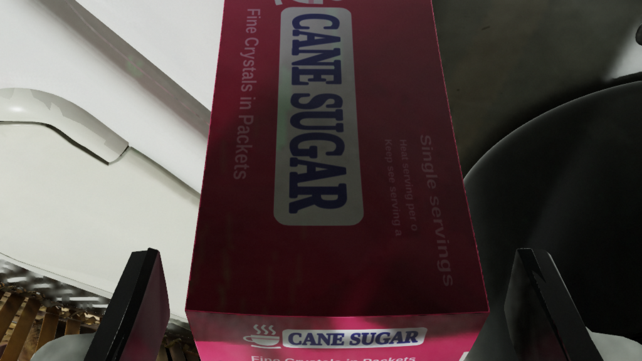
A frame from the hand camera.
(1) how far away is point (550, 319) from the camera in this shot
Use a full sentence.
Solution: Point (550, 319) has a depth from the camera of 5.2 inches.
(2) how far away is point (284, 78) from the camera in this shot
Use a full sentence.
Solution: Point (284, 78) has a depth from the camera of 7.2 inches.
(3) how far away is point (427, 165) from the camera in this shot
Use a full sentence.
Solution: Point (427, 165) has a depth from the camera of 6.5 inches.
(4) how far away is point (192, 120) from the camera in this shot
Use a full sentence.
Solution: Point (192, 120) has a depth from the camera of 12.3 inches.
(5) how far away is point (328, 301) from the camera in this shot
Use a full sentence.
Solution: Point (328, 301) has a depth from the camera of 5.5 inches.
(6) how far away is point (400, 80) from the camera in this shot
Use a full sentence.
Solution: Point (400, 80) has a depth from the camera of 7.2 inches.
